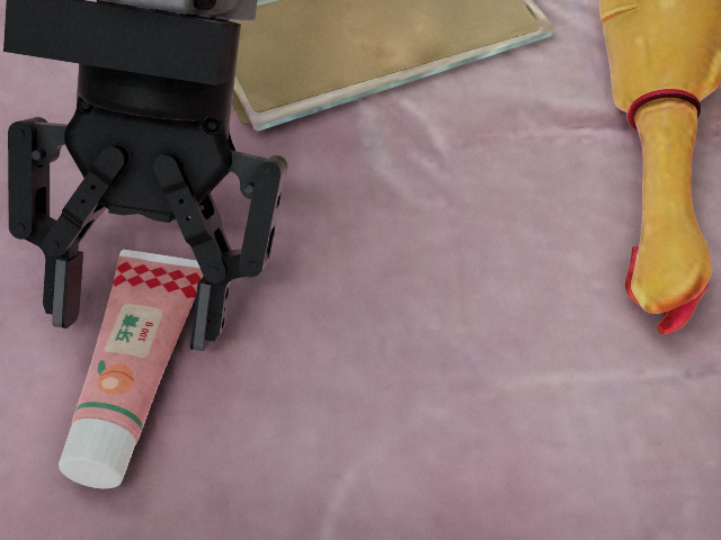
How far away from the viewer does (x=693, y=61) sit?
600 mm

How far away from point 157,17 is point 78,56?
38 millimetres

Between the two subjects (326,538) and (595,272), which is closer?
(326,538)

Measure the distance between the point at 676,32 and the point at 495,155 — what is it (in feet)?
0.438

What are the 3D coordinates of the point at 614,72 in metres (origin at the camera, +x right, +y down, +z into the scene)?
(0.162, -0.126, 0.633)

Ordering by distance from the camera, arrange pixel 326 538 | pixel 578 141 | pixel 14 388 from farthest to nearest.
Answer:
pixel 578 141
pixel 14 388
pixel 326 538

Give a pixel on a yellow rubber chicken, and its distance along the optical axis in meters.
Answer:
(660, 80), 0.601 meters

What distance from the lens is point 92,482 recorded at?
48.9cm

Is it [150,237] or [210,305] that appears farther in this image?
[150,237]

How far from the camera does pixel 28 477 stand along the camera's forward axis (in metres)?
0.501

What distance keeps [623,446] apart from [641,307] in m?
0.087

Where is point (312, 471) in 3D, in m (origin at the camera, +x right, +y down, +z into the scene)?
(-0.025, 0.104, 0.510)

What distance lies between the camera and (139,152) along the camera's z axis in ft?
1.602

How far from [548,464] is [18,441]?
274 mm

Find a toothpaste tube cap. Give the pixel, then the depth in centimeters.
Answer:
(95, 450), 47.4 centimeters

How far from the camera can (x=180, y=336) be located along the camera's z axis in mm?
545

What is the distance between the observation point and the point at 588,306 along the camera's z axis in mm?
568

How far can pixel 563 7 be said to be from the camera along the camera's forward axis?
0.690m

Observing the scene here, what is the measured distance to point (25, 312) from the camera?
54.8cm
